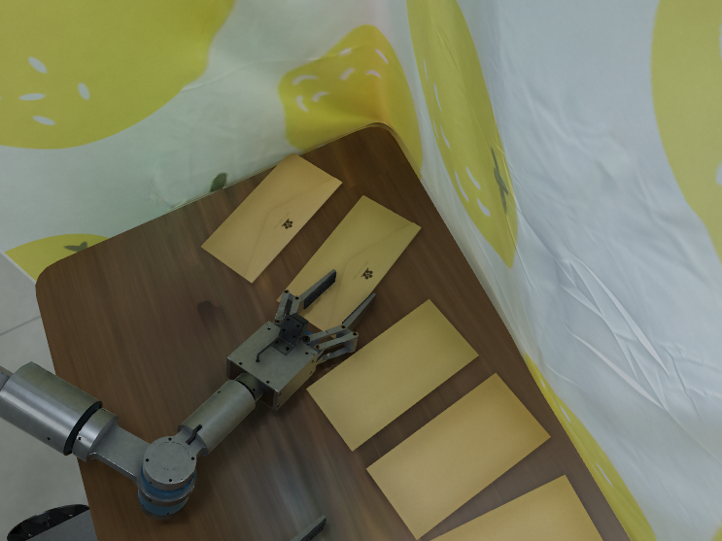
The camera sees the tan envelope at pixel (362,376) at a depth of 104.6cm.
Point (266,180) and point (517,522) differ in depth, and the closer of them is point (517,522).
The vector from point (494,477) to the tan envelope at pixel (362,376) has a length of 21.5cm.
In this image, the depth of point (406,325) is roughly 107.2cm.
